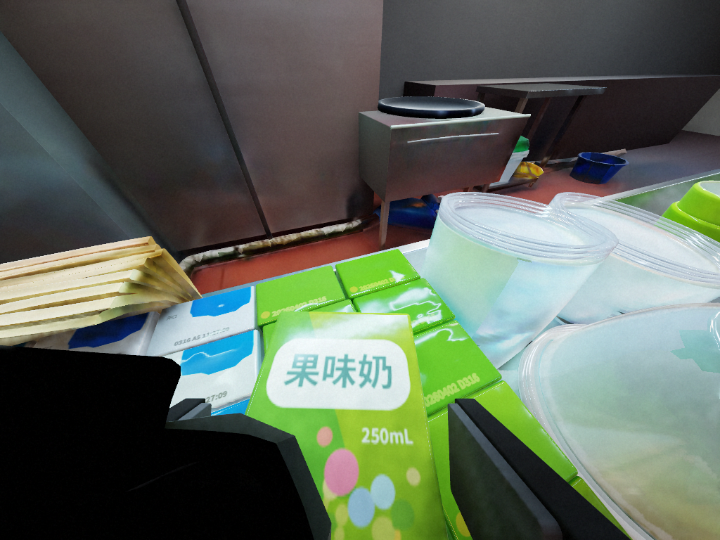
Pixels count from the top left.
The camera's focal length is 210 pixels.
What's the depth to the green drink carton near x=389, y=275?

177 mm

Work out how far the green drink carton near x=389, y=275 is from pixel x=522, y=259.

90 mm

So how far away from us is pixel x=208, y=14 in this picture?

771 mm

